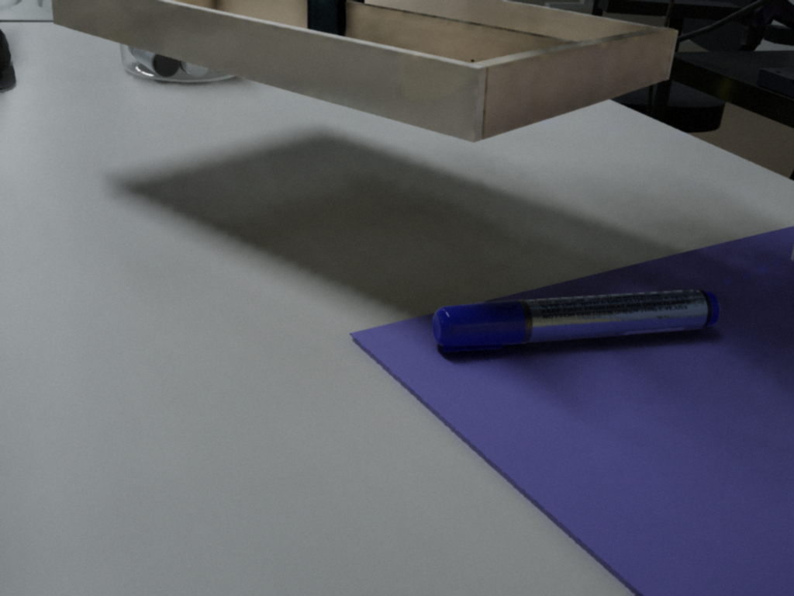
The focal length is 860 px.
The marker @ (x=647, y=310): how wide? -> 18 mm
